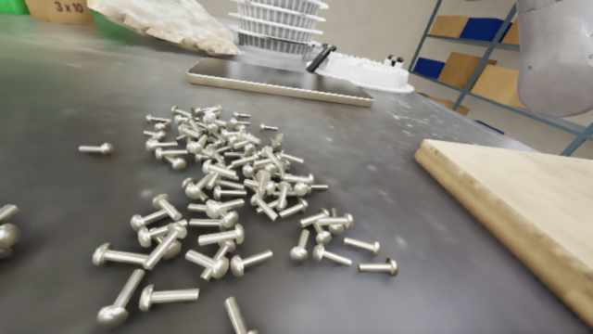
Of the heaped screw at (x=158, y=296) and the black phone at (x=327, y=93), the one nearer the lens is the heaped screw.
The spot at pixel (x=158, y=39) lies at roughly 9.7 in from the camera.
Measured from the camera, the spot at pixel (x=211, y=153) is 3.3 in away.
Along the camera's viewing axis, the spot at pixel (x=162, y=325) is 1.7 in out.
From where the picture was taken, the spot at pixel (x=206, y=99) is about 5.9 in away.
The segment joining the black phone at (x=327, y=93) and the heaped screw at (x=158, y=296) has a length of 7.3 in.
Measured in 3D, the distance from the spot at pixel (x=83, y=155) to the spot at pixel (x=162, y=325) is 3.0 in.
